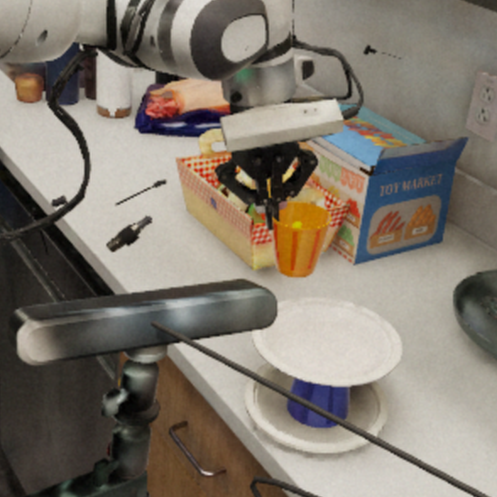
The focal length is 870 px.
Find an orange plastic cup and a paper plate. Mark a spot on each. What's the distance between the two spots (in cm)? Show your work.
Orange plastic cup: at (306, 247), depth: about 110.7 cm
Paper plate: at (308, 333), depth: about 106.9 cm
Difference in the image plane: about 10.3 cm
Depth difference = 110.7 - 106.9 = 3.8 cm
Total distance = sqrt(difference in the image plane^2 + depth difference^2) = sqrt(10.3^2 + 3.8^2) = 11.0 cm
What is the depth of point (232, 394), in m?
1.092
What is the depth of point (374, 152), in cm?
142.6
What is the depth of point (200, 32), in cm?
87.9
